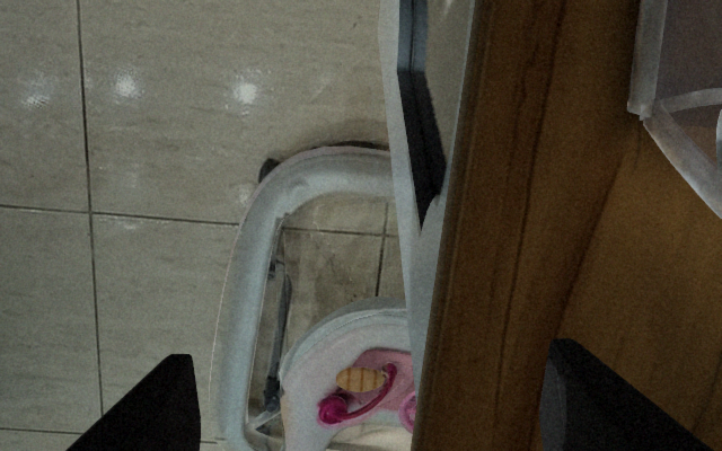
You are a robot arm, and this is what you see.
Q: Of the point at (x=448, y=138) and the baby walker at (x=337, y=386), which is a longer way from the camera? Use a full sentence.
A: Between the point at (x=448, y=138) and the baby walker at (x=337, y=386), the one lying at greater depth is the baby walker at (x=337, y=386).
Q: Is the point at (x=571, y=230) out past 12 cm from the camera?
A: Yes
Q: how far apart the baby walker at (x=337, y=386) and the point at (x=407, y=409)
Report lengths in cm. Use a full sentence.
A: The baby walker at (x=337, y=386) and the point at (x=407, y=409) sit about 9.8 cm from each other.
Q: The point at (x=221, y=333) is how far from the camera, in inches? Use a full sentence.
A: The camera sees the point at (x=221, y=333) at a depth of 53.2 in.
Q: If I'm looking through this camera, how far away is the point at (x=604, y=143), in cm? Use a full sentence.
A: In camera coordinates, the point at (x=604, y=143) has a depth of 26.6 cm.
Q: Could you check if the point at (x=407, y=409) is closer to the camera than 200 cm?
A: Yes
